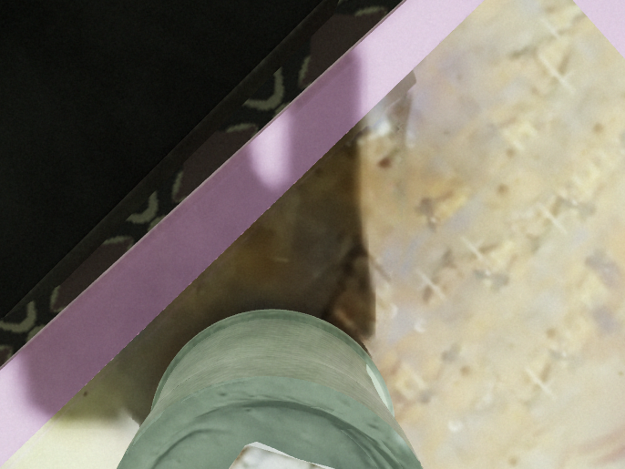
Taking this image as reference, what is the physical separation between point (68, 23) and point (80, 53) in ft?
0.10

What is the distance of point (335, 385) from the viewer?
0.552 feet

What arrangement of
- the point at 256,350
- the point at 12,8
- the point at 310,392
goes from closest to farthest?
the point at 310,392 → the point at 256,350 → the point at 12,8

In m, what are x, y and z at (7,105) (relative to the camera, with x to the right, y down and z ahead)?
(-0.296, -0.126, 0.714)

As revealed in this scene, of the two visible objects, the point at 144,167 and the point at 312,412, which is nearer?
the point at 312,412

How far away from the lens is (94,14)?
2.329ft

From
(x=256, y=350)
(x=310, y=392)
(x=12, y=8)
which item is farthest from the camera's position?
(x=12, y=8)

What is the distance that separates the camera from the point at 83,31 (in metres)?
0.71

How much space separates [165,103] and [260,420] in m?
0.59

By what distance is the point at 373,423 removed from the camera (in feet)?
0.54

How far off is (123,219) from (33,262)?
0.18 meters

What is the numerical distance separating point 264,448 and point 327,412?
16 mm

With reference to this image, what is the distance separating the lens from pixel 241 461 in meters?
0.17

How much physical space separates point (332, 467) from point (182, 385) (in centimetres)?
4.0

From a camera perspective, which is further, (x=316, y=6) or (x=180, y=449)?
(x=316, y=6)

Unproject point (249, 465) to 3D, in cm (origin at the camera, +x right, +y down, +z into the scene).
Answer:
(-1.4, 5.2, 16.6)

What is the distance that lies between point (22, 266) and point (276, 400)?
24.70 inches

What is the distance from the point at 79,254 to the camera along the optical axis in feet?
2.72

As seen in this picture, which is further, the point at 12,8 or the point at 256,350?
the point at 12,8

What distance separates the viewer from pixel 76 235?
73.0cm

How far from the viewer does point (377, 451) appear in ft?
0.56

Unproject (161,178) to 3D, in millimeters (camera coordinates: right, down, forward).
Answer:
(-178, -66, 877)

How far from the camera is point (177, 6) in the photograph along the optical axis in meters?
0.71
